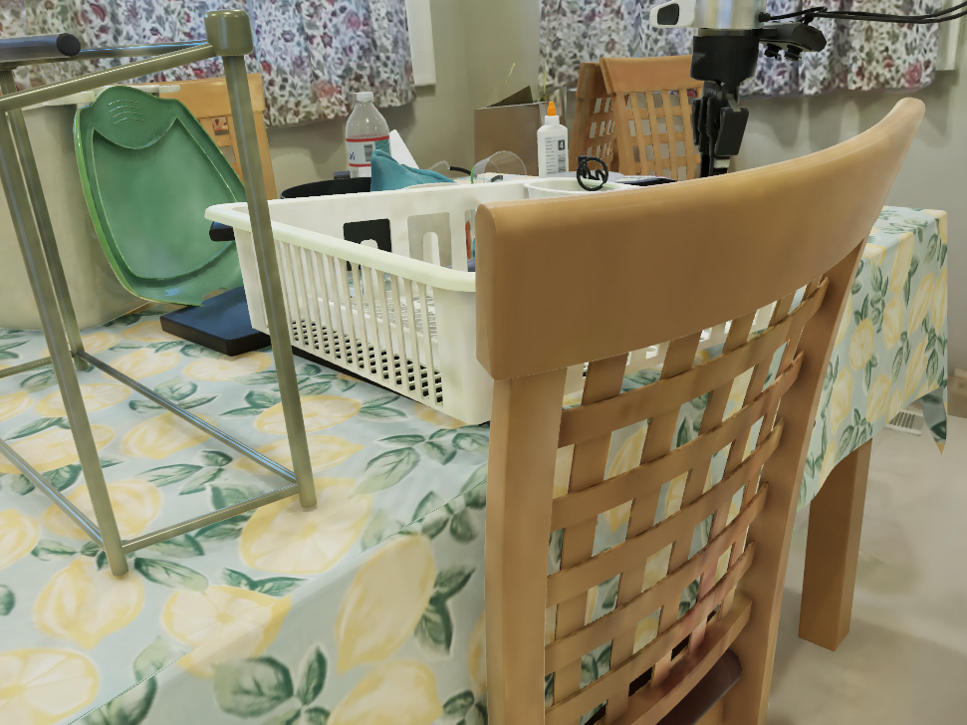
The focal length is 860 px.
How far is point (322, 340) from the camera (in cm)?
65.9
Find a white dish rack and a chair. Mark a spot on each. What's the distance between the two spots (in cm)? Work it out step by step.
White dish rack: pixel (302, 225), depth ≈ 76.1 cm
Chair: pixel (620, 83), depth ≈ 214.8 cm
Difference in the image plane ≈ 76.9 cm
Depth difference = 214.8 - 76.1 = 138.7 cm
Distance = √(difference in the image plane² + depth difference²) = √(76.9² + 138.7²) = 158.6 cm
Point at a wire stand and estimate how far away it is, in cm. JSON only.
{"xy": [221, 41], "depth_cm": 42.0}
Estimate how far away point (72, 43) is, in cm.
43.6
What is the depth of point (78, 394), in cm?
43.1
